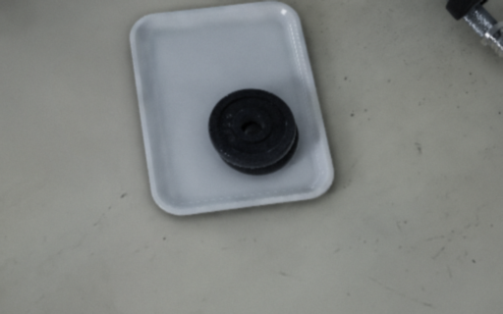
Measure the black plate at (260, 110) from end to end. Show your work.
Actual span ~ 9.5 cm
Opposite edges: (208, 128), (295, 128)
Span in the image = 295 - 208 = 87 px
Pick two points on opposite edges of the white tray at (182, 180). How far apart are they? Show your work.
Actual span ~ 19.9 cm
Opposite edges: (140, 118), (317, 94)
Span in the image = sqrt((317 - 140)**2 + (118 - 94)**2) = 179 px
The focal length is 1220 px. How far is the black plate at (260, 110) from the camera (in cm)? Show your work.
Distance = focal length * actual span / span in the image = 1220 * 9.5 / 87 = 133.2 cm
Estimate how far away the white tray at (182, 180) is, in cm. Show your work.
Distance = focal length * actual span / span in the image = 1220 * 19.9 / 179 = 135.6 cm
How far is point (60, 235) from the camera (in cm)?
128.8
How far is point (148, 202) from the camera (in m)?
1.311
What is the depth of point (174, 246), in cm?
128.6
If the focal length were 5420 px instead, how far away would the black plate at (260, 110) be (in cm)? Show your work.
Distance = focal length * actual span / span in the image = 5420 * 9.5 / 87 = 591.8 cm
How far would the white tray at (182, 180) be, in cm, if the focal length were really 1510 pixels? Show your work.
Distance = focal length * actual span / span in the image = 1510 * 19.9 / 179 = 167.9 cm
